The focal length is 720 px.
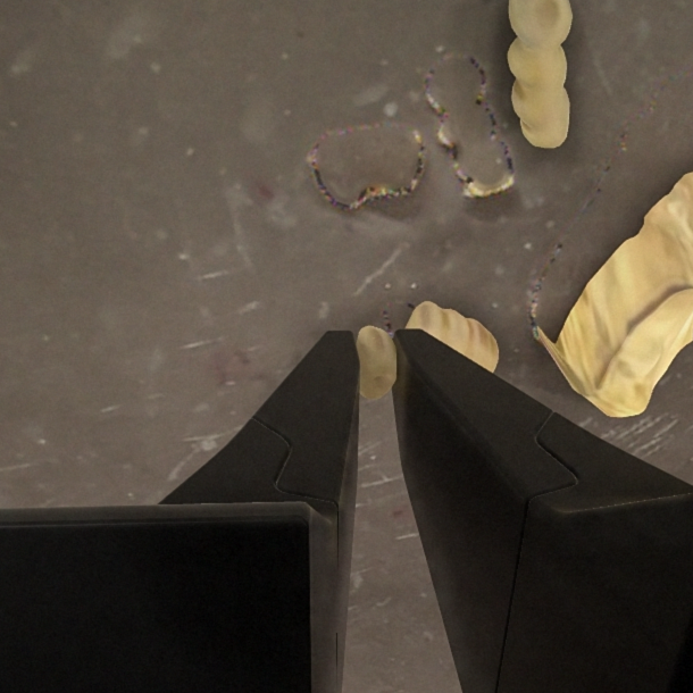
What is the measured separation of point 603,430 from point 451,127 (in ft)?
0.26

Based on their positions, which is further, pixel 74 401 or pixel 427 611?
pixel 427 611

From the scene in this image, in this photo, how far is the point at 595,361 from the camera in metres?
0.14

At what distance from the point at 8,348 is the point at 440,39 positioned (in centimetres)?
10.4

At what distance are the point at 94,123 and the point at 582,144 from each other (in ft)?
0.30

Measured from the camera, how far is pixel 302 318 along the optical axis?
0.493 feet

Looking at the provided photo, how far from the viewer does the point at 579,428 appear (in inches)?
2.90

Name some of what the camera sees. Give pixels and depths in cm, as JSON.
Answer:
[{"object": "yellow dental model", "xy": [661, 291], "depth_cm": 13.0}]

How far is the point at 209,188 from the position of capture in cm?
13.6

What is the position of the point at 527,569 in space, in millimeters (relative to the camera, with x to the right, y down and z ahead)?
(15, 19, 62)

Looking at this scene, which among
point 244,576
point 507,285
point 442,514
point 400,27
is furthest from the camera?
point 507,285

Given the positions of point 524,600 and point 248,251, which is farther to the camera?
point 248,251

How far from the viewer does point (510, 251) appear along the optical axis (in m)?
0.15

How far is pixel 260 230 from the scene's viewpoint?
5.55 inches

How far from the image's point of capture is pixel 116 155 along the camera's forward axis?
132mm

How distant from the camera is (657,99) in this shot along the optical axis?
0.449ft

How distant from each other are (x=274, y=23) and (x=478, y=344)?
0.233 feet

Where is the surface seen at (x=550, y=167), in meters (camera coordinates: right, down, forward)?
(0.039, -0.034, 0.141)
